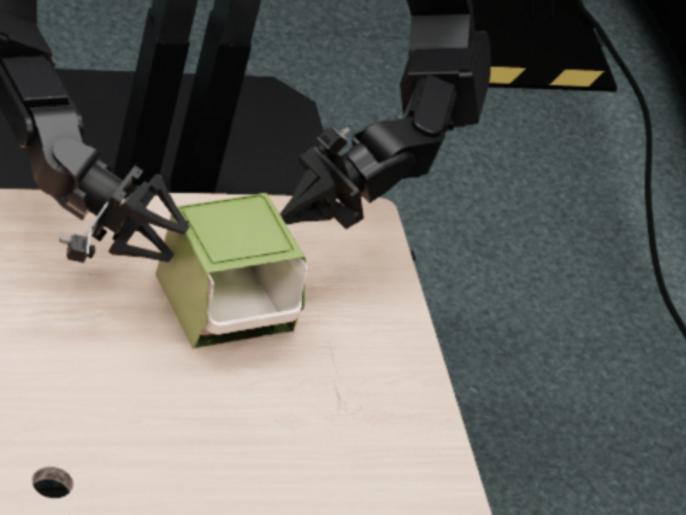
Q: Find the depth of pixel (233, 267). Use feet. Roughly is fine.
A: About 11 ft.
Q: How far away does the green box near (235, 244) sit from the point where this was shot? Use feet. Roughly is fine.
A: About 11 ft.
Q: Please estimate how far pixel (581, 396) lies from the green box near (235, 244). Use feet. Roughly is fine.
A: About 4 ft.
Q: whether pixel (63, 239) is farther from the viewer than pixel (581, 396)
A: No.
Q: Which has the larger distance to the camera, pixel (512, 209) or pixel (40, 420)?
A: Pixel (512, 209).
